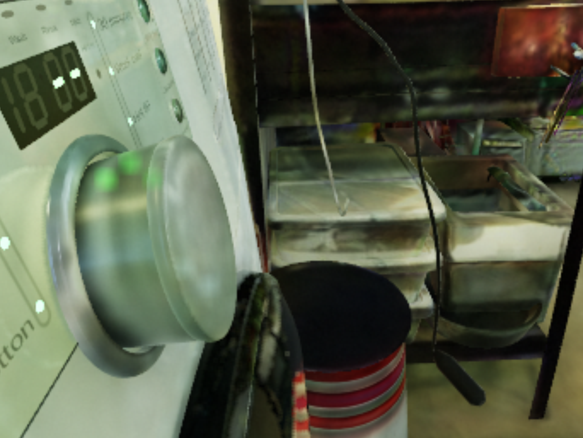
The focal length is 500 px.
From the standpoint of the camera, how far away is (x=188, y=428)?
0.509 ft

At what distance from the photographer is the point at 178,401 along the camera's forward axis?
0.148 metres

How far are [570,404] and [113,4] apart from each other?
1.341m

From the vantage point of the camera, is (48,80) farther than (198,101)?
No

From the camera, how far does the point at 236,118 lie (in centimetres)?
81.5

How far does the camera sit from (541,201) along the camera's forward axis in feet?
3.622

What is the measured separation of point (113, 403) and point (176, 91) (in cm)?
13.2

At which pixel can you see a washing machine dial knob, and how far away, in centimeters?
(181, 263), 10.2 centimeters

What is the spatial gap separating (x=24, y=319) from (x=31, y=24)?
62mm

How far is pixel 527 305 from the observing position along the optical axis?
109.4 centimetres

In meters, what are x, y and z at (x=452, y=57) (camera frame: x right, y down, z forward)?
(0.257, -0.261, 0.794)

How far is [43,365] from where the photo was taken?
9.1 centimetres

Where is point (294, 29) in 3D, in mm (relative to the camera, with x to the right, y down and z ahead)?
(4, -297, 769)

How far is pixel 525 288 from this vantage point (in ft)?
3.513

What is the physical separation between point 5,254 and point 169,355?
69 mm

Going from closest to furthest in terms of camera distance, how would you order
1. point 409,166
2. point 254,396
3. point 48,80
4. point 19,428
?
point 19,428 < point 48,80 < point 254,396 < point 409,166

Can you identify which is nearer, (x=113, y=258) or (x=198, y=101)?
(x=113, y=258)

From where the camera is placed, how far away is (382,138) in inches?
66.95
